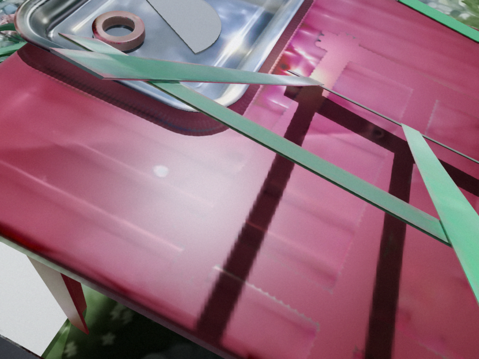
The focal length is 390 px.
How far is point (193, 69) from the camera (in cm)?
13.8
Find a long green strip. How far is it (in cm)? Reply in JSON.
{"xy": [412, 3], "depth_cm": 44.0}
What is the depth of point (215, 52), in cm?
35.3
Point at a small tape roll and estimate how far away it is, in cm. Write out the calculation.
Location: (131, 43)
Endpoints: (96, 17), (143, 40)
Apparent size = √((143 - 96)² + (40 - 17)²) = 52 px
True size ≈ 4.6 cm
Depth = focal length × true size / apparent size = 390 × 4.6 / 52 = 34.5 cm
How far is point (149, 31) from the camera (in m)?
0.357
